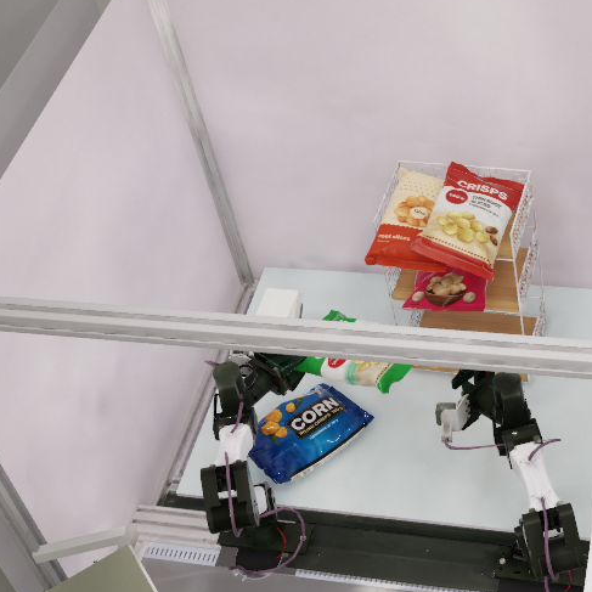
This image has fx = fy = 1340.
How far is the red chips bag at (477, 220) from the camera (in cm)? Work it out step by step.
True size ≈ 15.6 cm
Opposite edges: (435, 204), (504, 231)
Apparent size = sqrt((504 - 435)^2 + (231 - 204)^2) = 74 px
Distance from the camera = focal length * true size / apparent size = 1340 * 15.6 / 74 = 282.5 cm
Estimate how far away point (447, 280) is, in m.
2.93
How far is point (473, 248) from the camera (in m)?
2.75
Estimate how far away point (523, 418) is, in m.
2.59
